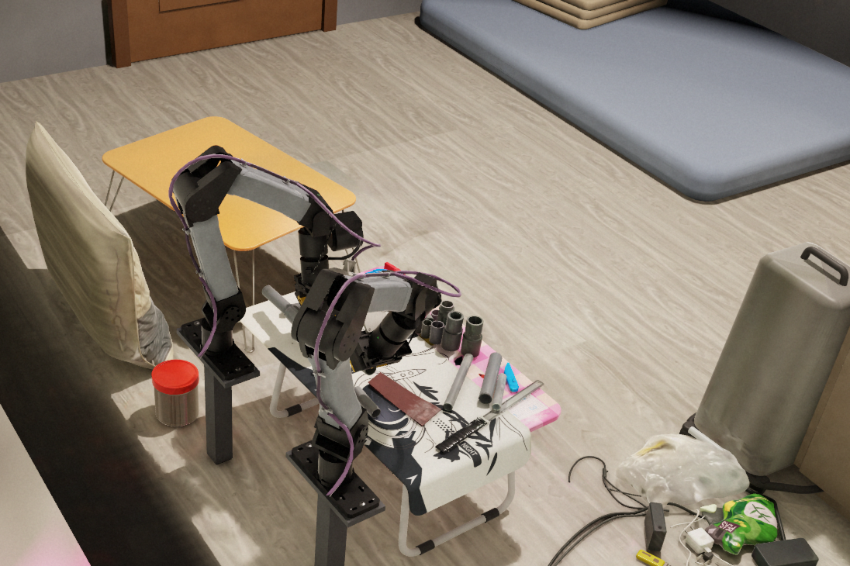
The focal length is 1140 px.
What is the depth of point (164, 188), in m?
2.91
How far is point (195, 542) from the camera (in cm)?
233.5
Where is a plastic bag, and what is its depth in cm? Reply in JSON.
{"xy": [688, 474], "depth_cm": 250.9}
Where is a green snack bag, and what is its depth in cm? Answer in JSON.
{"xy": [758, 511], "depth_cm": 246.5}
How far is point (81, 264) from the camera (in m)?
2.58
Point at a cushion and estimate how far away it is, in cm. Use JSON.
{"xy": [108, 260], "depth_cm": 246.2}
